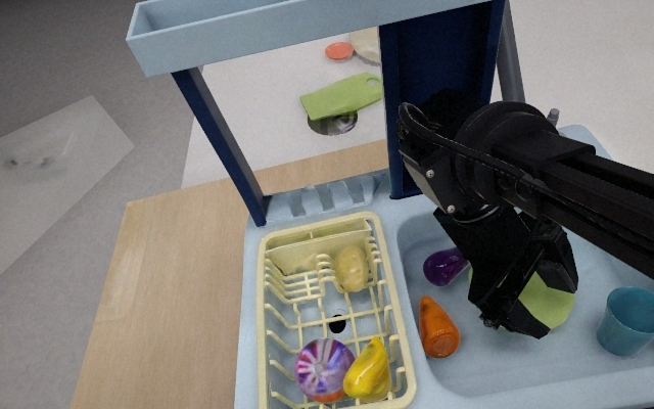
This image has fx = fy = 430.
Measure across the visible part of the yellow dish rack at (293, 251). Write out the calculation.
Actual span ≈ 11.3 cm
Edges: (255, 312), (401, 309)
Span in the image = √((401 − 255)² + (312 − 309)²) = 146 px
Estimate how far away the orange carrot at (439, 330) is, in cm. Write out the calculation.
Actual span ≈ 4.4 cm
Edges: (436, 301), (442, 357)
Span in the image = √((442 − 436)² + (357 − 301)²) = 56 px
Distance from the camera = focal length × actual span / span in the image = 430 × 4.4 / 56 = 33.8 cm
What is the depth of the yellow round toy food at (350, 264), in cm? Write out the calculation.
Actual span ≈ 3.9 cm
Edges: (348, 246), (355, 291)
Span in the image = √((355 − 348)² + (291 − 246)²) = 46 px
Distance from the camera = focal length × actual span / span in the image = 430 × 3.9 / 46 = 36.5 cm
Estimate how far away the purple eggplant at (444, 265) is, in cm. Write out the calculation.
Actual span ≈ 2.7 cm
Edges: (434, 253), (454, 278)
Span in the image = √((454 − 434)² + (278 − 253)²) = 32 px
Distance from the camera = focal length × actual span / span in the image = 430 × 2.7 / 32 = 36.3 cm
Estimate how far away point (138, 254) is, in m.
0.557
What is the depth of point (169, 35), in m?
0.232
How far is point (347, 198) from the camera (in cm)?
38.0
